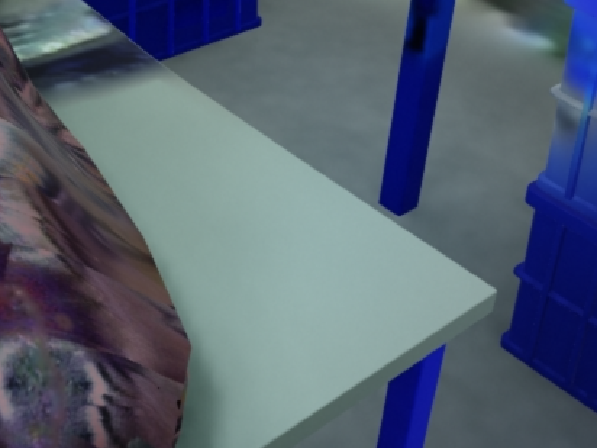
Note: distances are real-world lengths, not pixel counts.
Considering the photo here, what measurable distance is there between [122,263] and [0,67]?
0.277 meters

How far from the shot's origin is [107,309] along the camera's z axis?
0.780m

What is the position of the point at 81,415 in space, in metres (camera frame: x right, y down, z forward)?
(-0.137, 0.121, 0.697)

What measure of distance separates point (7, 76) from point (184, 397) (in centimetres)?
37.6

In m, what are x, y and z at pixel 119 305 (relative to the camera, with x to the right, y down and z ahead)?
(-0.130, 0.059, 0.799)

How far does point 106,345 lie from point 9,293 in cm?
7.3

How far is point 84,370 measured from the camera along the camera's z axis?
71.8 centimetres

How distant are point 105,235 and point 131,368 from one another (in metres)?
0.153

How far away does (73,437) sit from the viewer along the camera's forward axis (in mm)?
686

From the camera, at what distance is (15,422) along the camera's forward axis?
68.6cm

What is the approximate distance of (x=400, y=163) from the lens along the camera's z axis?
2.244m

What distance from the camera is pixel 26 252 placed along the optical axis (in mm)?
755

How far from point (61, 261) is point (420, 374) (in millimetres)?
396

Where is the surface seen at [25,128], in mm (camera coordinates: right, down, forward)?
(-216, -76, 868)

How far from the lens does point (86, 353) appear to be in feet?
2.391

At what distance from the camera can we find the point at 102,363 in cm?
73.0

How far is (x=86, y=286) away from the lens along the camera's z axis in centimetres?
77.8

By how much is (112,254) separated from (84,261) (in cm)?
5.4
